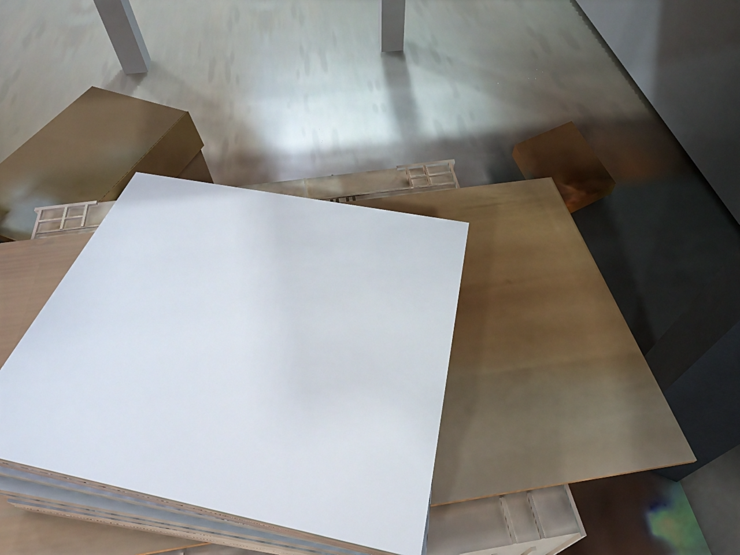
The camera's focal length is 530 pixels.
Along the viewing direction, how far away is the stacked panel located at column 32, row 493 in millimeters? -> 330 mm
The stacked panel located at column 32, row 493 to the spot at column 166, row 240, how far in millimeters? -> 186 mm
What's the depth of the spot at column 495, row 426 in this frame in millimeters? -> 415 mm
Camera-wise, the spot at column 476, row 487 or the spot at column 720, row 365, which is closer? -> The spot at column 476, row 487
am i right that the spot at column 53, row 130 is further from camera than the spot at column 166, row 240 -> Yes
